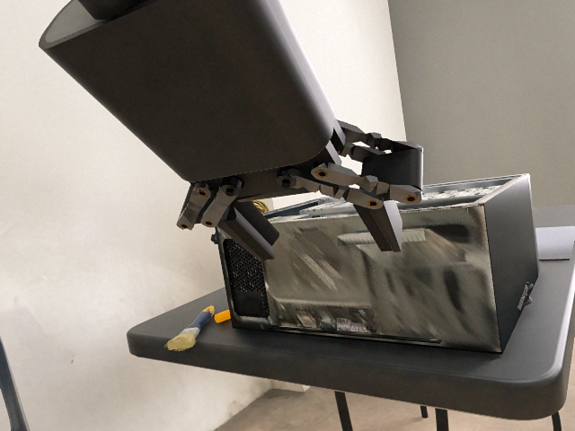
Where along the depth axis is the point at x=241, y=47, counting from the camera? (in centimeters)
Answer:
Approximately 16.4 centimetres
Check which of the point at x=277, y=236 and the point at x=435, y=224 is farther from the camera.
Answer:
The point at x=435, y=224
Checking: how far is the point at x=461, y=290 from my camera right now? (in centimeters)
Answer:
Approximately 52.9 centimetres
Please tell me the depth of the point at x=236, y=100 as seen from the camera. (in centimeters)
Answer:
Approximately 18.4 centimetres
Work out which of the point at x=213, y=42 and the point at x=213, y=141 is closer to the camera.
Answer:
The point at x=213, y=42
Say how far the point at x=241, y=47 is from the point at x=277, y=236. (in centimeters)
Answer:
Approximately 18.7 centimetres
